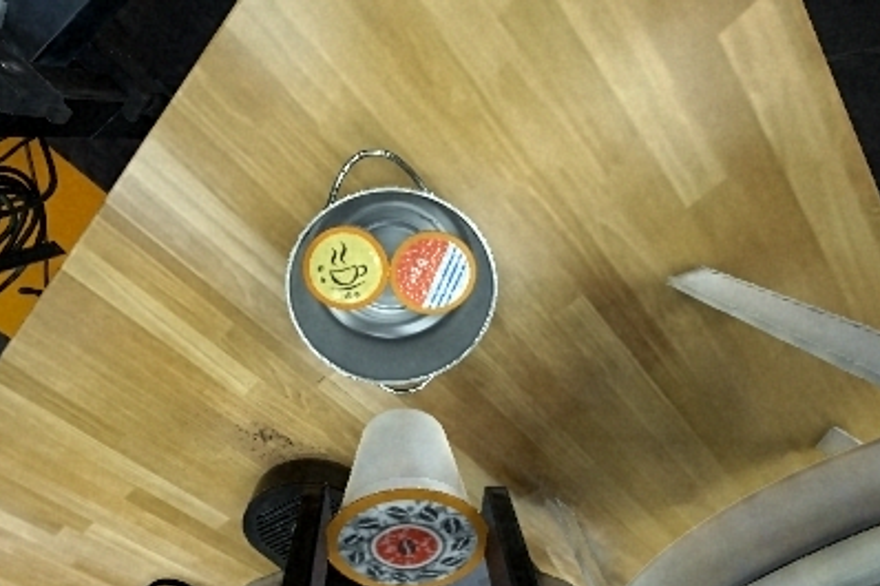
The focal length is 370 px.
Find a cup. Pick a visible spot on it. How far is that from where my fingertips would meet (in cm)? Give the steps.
Where the fingertips would meet: pixel (405, 499), depth ≈ 12.4 cm
Cup: pixel (361, 266), depth ≈ 21.8 cm
Forward = object depth - fingertip depth = 21.8 - 12.4 = 9.4 cm
Right of the fingertips ≈ -2.1 cm
Down from the fingertips ≈ -9.0 cm
Distance = sqrt(forward^2 + right^2 + down^2) = sqrt(9.4^2 + (-2.1)^2 + (-9.0)^2) = 13.2 cm
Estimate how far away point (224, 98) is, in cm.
22.1
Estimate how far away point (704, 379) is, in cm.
30.3
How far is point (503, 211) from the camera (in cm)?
24.7
